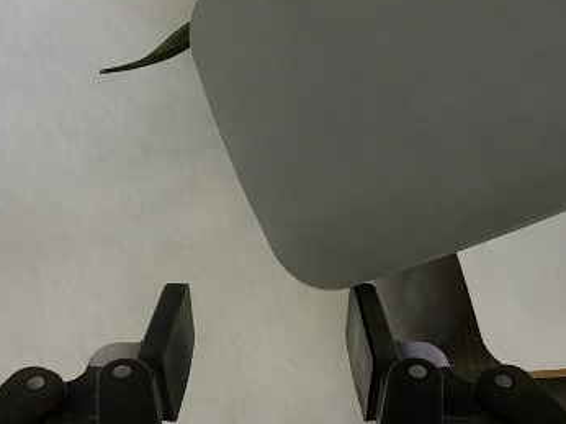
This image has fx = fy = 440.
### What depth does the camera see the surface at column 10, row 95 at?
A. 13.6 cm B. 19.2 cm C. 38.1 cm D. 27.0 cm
C

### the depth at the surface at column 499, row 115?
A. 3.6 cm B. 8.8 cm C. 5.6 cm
B

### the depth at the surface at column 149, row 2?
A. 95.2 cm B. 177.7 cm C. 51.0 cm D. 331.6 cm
C

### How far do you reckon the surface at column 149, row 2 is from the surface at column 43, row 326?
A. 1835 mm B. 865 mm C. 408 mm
C

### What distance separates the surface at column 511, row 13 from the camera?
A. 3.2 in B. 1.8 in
A

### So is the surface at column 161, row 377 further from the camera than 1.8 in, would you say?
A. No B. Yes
B

